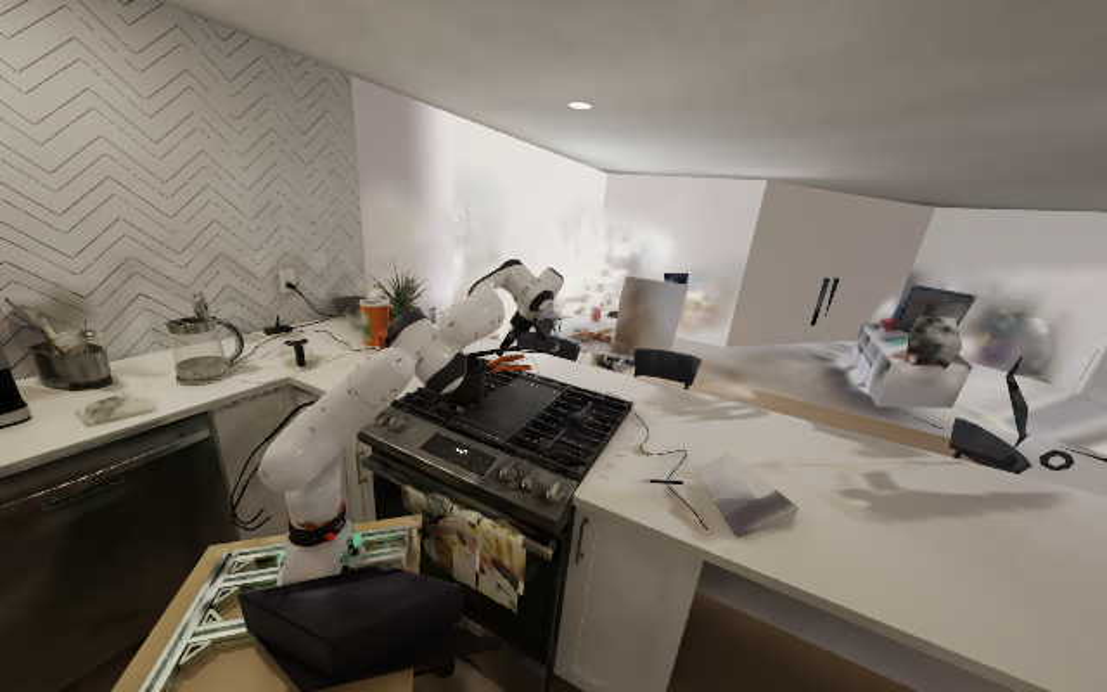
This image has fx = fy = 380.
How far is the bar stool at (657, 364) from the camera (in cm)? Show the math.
Physical size: about 31.0 cm
Edges: (634, 359), (696, 374)
Apparent size = sqrt((696 - 634)^2 + (374 - 359)^2) = 64 px
Distance = focal length * physical size / apparent size = 380 * 31.0 / 64 = 184.1 cm
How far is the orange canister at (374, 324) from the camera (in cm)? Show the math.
Physical size: about 24.3 cm
Edges: (374, 297), (374, 345)
Apparent size = 345 - 297 = 48 px
Distance = focal length * physical size / apparent size = 380 * 24.3 / 48 = 192.4 cm
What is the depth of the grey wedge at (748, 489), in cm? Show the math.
Physical size: about 26.3 cm
Edges: (726, 453), (771, 528)
Apparent size = sqrt((771 - 726)^2 + (528 - 453)^2) = 87 px
Distance = focal length * physical size / apparent size = 380 * 26.3 / 87 = 114.9 cm
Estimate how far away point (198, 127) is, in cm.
161.7
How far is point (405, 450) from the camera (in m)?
1.205
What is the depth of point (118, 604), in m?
1.256
